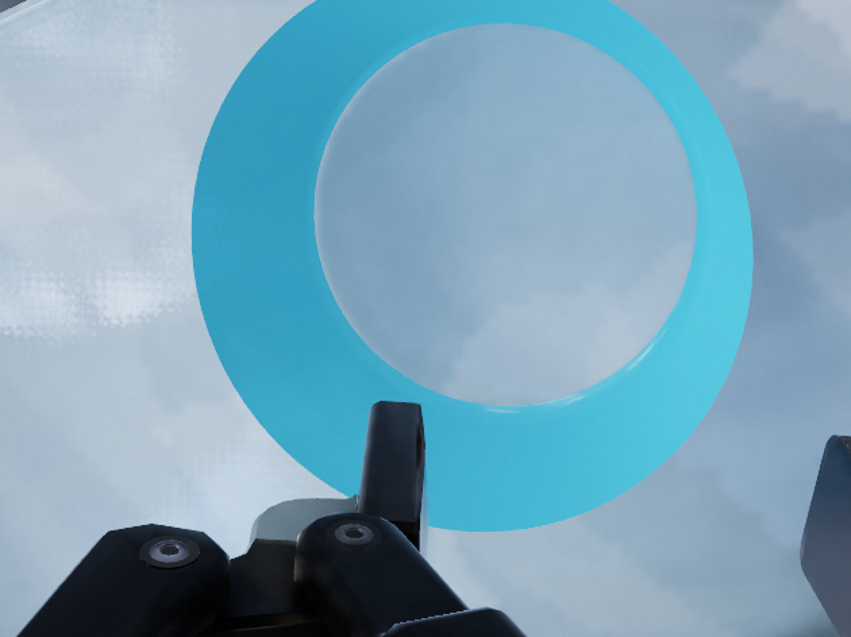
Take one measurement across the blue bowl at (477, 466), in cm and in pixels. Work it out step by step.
Physical size ≈ 12.1 cm
Edges: (193, 265), (753, 265)
Size in the image = 753 - 193 = 560 px
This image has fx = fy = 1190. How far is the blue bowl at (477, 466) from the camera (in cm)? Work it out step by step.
Distance from the camera = focal length · physical size / size in the image = 1190 · 12.1 / 560 = 25.7 cm
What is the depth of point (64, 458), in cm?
34.9
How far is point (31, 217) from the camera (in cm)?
32.2
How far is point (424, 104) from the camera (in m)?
0.279
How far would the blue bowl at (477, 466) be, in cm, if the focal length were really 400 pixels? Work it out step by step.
Distance from the camera = focal length · physical size / size in the image = 400 · 12.1 / 560 = 8.6 cm
